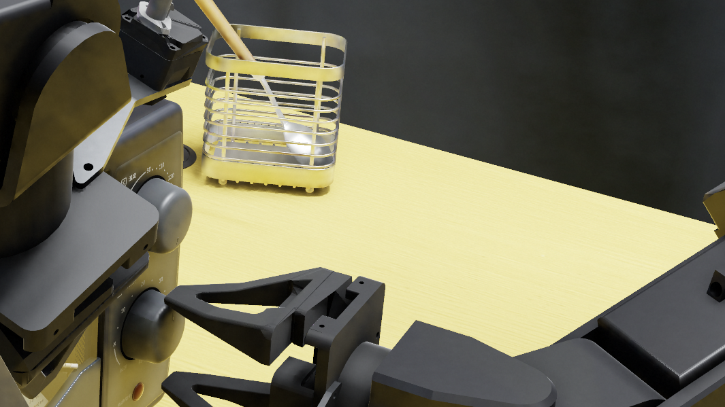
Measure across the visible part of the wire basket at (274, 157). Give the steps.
True size ≈ 12.2 cm
Opposite edges: (263, 183), (278, 27)
Size in pixels = sqrt((278 - 263)^2 + (183 - 27)^2) = 157 px
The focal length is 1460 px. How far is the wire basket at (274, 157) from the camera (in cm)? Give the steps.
Depth = focal length * true size / size in pixels = 1460 * 12.2 / 157 = 113.5 cm
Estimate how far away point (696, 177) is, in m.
1.630
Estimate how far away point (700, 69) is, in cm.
157.8
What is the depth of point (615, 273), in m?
1.026
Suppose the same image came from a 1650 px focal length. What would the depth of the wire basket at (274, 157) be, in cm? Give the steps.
Depth = focal length * true size / size in pixels = 1650 * 12.2 / 157 = 128.2 cm
